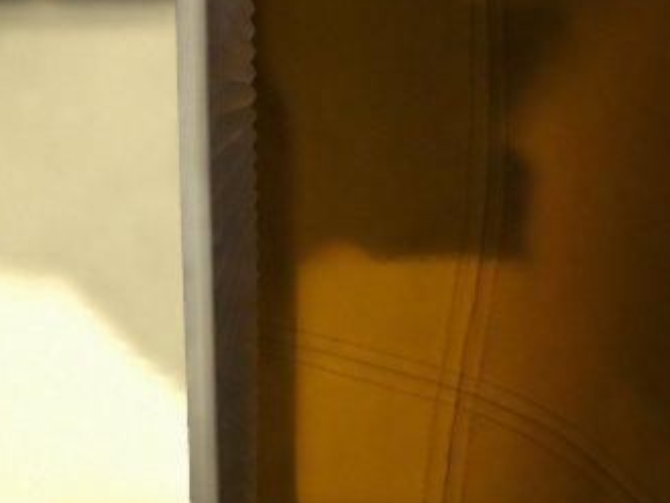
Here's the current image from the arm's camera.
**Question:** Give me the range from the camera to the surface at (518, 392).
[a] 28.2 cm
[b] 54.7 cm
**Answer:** [a] 28.2 cm

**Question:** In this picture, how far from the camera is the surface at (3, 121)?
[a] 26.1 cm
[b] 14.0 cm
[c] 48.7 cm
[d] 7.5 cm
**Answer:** [a] 26.1 cm

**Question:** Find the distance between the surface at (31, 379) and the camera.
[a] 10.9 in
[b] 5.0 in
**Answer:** [a] 10.9 in

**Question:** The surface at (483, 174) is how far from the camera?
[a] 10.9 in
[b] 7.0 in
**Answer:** [a] 10.9 in

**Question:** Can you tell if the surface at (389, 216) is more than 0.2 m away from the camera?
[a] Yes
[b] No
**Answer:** [a] Yes

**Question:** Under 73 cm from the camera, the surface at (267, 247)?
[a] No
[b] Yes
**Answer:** [b] Yes

